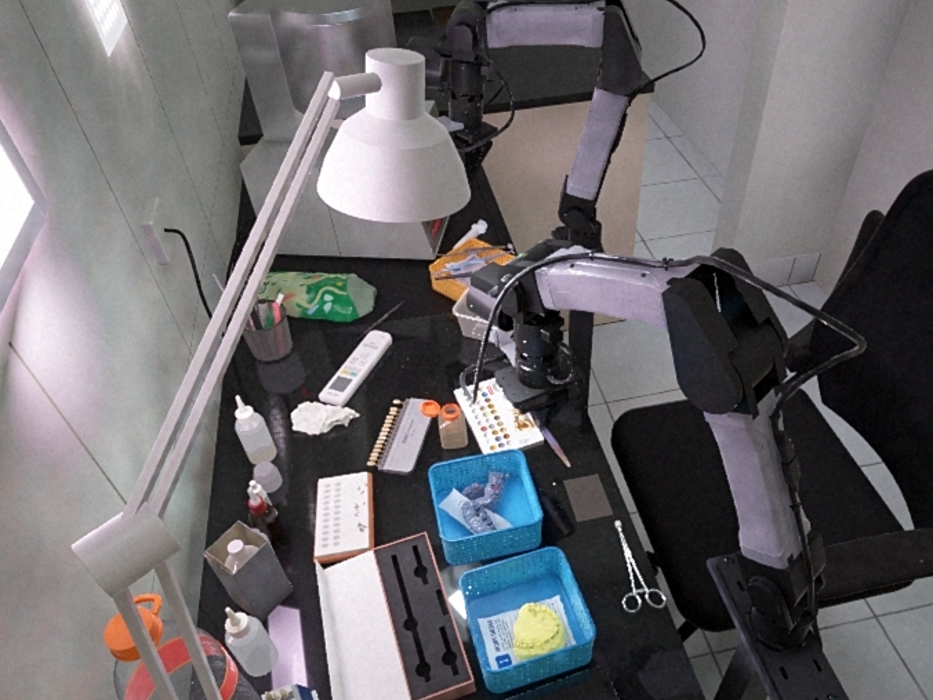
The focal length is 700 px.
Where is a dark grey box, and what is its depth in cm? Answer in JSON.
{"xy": [250, 584], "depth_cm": 82.4}
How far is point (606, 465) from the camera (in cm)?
102.6
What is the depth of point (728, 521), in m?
1.241
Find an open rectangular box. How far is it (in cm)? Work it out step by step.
Pixel: (365, 598)
Edges: (325, 648), (452, 614)
Size in pixels = √((452 − 325)² + (648 − 614)²) = 131 px
Actual size ≈ 15.1 cm
Depth = focal length × actual size / size in pixels = 700 × 15.1 / 131 = 80.7 cm
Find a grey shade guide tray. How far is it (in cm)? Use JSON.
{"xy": [391, 461], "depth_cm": 103.5}
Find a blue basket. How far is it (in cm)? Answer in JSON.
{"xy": [550, 587], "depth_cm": 89.0}
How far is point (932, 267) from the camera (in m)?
1.171
